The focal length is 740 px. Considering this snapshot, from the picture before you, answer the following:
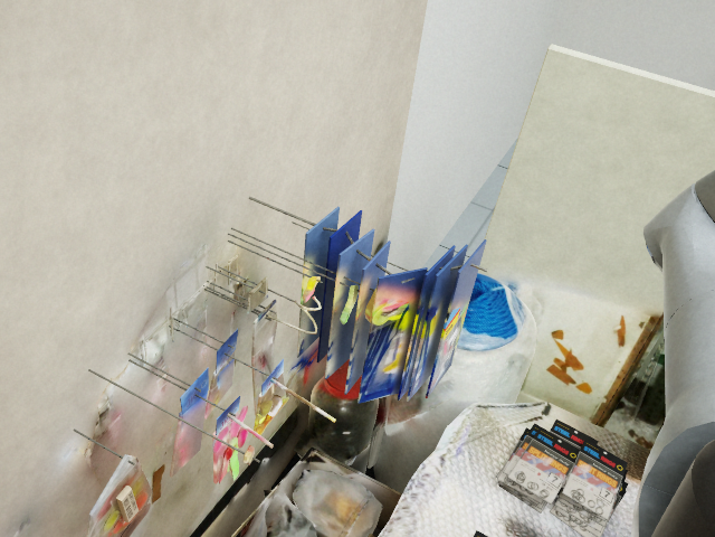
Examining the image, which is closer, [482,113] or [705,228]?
[705,228]

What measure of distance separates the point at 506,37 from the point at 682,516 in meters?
2.193

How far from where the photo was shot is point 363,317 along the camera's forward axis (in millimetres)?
915

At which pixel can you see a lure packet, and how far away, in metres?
[468,283], 0.896 metres

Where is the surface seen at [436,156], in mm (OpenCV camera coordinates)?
(227, -323, 2120)

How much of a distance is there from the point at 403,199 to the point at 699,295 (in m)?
1.513

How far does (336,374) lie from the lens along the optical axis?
1367 millimetres

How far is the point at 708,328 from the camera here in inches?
18.10

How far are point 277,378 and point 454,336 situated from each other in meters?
0.238

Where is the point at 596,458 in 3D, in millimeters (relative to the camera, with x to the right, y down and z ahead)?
(348, 276, 1074)

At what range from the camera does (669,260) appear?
1.866 ft

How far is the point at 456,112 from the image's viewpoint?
2.135 m

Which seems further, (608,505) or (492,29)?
(492,29)

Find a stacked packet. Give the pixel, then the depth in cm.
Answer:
(535,427), 111.4 cm

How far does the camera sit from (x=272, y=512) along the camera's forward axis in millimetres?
1253

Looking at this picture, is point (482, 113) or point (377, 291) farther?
point (482, 113)

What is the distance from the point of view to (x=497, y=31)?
7.242 feet

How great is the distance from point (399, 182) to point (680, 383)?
4.864ft

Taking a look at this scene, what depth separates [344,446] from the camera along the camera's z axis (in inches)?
55.64
